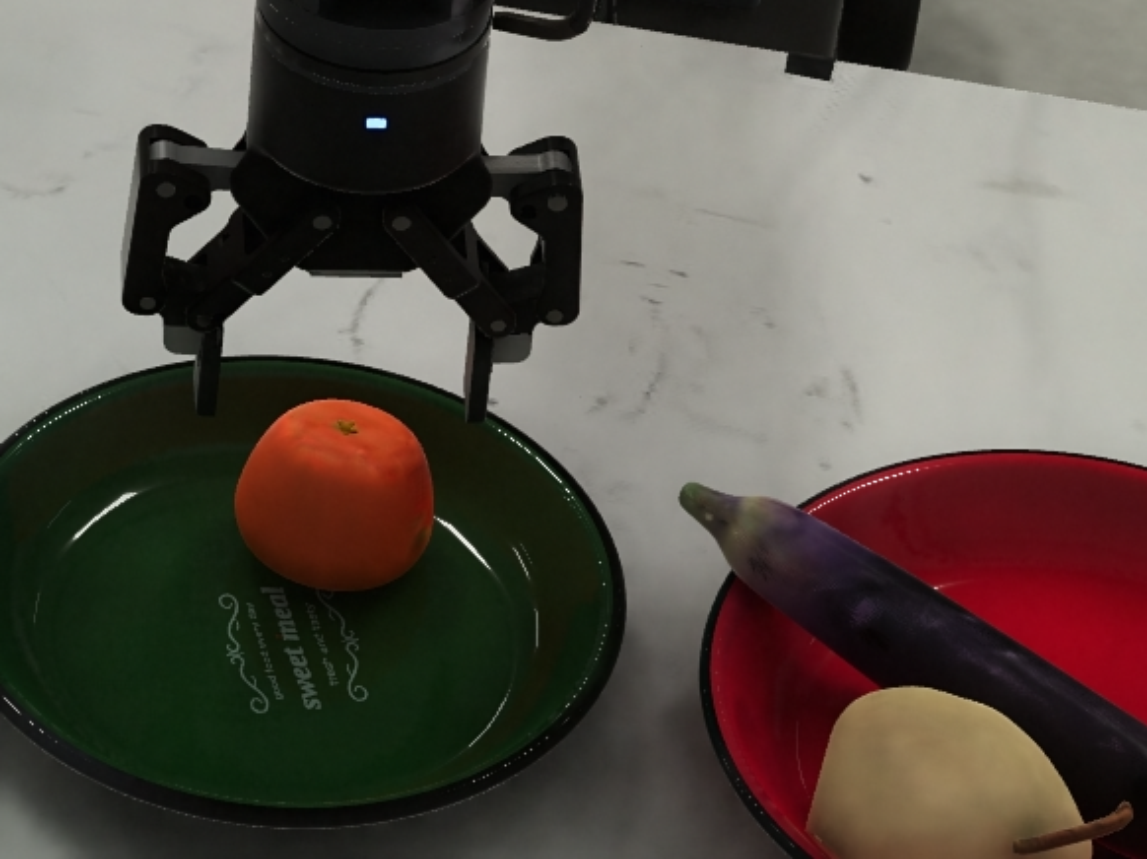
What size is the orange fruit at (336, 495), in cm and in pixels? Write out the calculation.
True size ≈ 6.6 cm
Edge pixels: (235, 495), (433, 495)
Apparent size = 433 - 235 = 198 px
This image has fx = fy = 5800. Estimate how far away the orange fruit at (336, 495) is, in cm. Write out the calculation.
Distance from the camera = focal length * true size / apparent size = 5800 * 6.6 / 198 = 193.3 cm
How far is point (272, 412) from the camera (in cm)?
198.5
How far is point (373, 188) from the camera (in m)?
1.81
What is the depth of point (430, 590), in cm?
194.6
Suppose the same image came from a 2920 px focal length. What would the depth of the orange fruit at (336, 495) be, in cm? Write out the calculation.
Distance from the camera = focal length * true size / apparent size = 2920 * 6.6 / 198 = 97.3 cm
